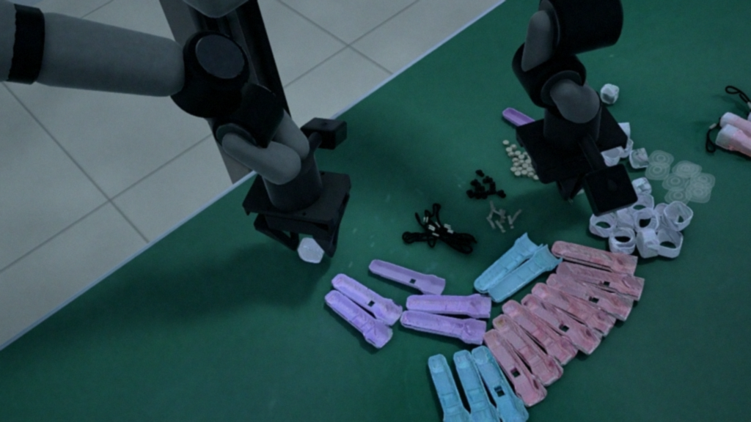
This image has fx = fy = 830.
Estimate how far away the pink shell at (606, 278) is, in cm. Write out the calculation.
Physical size ≈ 9.0 cm
Edges: (558, 263), (642, 290)
Size in pixels = sqrt((642 - 558)^2 + (290 - 263)^2) = 88 px
Distance from the camera = focal length * physical size / size in pixels = 830 * 9.0 / 88 = 84.9 cm
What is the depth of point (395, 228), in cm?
96.9
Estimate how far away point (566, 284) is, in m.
0.884
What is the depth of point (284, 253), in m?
0.967
